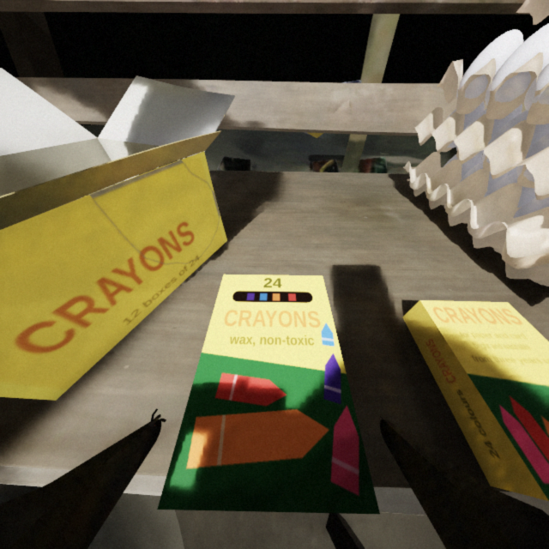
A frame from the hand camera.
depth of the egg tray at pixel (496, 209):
18.2 cm
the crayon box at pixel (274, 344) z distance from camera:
8.2 cm
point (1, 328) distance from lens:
7.8 cm
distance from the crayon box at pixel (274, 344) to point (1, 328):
13.0 cm
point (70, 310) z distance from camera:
9.8 cm
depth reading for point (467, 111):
20.3 cm
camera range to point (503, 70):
15.8 cm
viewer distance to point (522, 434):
7.9 cm
